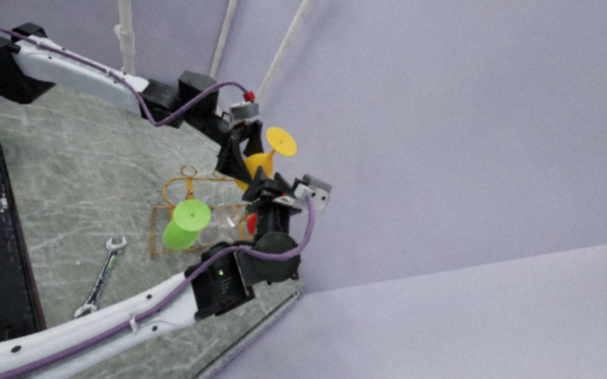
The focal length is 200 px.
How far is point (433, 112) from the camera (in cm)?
46.0
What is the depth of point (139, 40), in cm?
77.8
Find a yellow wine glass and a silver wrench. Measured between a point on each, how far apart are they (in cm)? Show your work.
Yellow wine glass: pixel (288, 146), depth ≈ 43.1 cm
Silver wrench: pixel (93, 297), depth ≈ 52.3 cm
Offset across the image ≈ 64.2 cm
Depth offset = 52.3 − 43.1 = 9.2 cm
Total distance = √(offset across the image² + depth offset²) = √(64.2² + 9.2²) = 64.9 cm
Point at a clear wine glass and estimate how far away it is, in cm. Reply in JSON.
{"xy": [229, 218], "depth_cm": 49.2}
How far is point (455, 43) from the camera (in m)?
0.414
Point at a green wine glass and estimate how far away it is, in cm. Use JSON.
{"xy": [189, 223], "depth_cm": 43.6}
